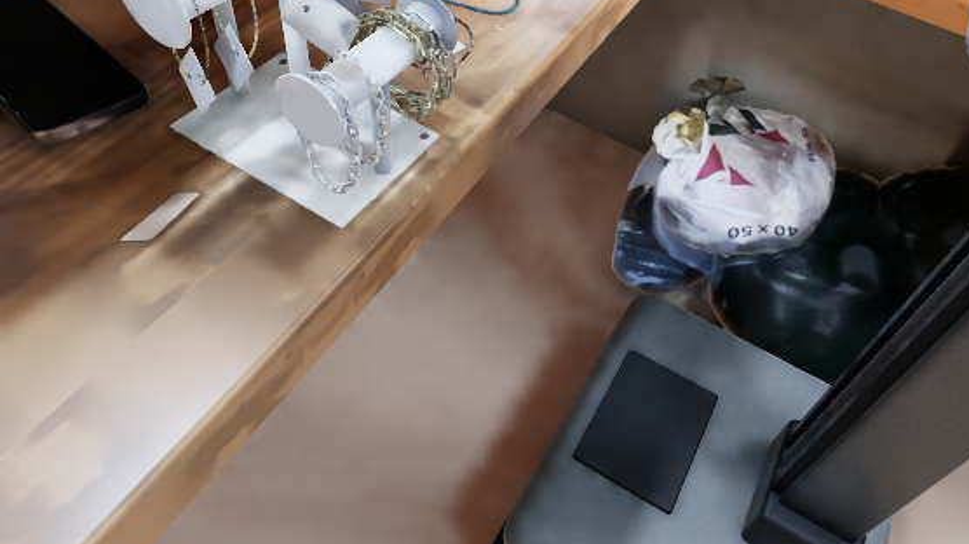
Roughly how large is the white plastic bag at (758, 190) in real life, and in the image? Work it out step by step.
True span ~ 32.4 cm
Edge pixels: (655, 127), (816, 226)
Span in the image = sqrt((816 - 655)**2 + (226 - 127)**2) = 189 px
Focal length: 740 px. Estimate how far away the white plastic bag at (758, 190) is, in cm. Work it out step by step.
Distance from the camera = focal length * true span / span in the image = 740 * 32.4 / 189 = 126.9 cm
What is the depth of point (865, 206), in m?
1.346
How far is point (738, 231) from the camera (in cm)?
124.1
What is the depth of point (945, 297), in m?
0.664
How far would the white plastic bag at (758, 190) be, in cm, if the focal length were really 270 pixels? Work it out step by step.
Distance from the camera = focal length * true span / span in the image = 270 * 32.4 / 189 = 46.3 cm
